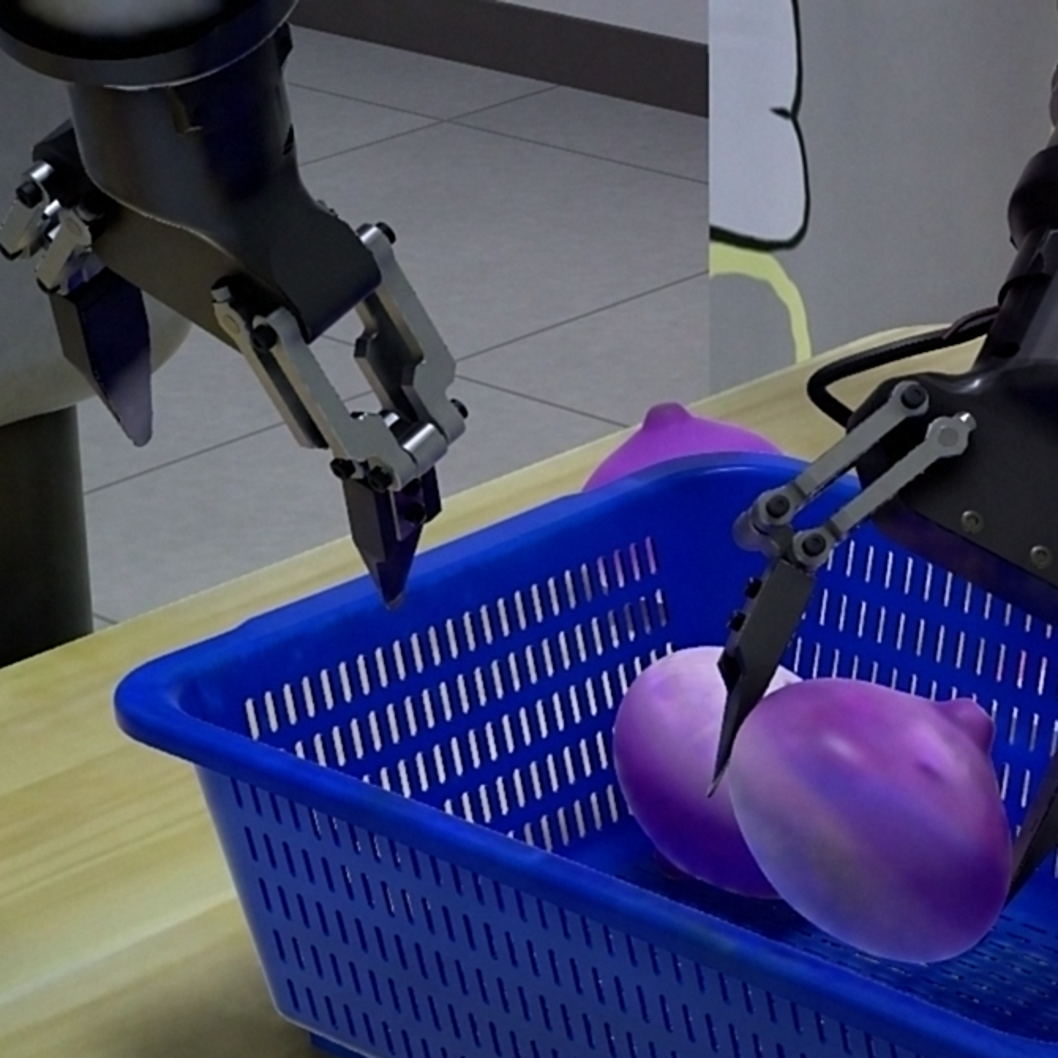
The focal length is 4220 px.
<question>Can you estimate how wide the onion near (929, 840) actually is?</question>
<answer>around 70 millimeters</answer>
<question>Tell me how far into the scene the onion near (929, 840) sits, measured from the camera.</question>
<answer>around 1018 millimeters</answer>
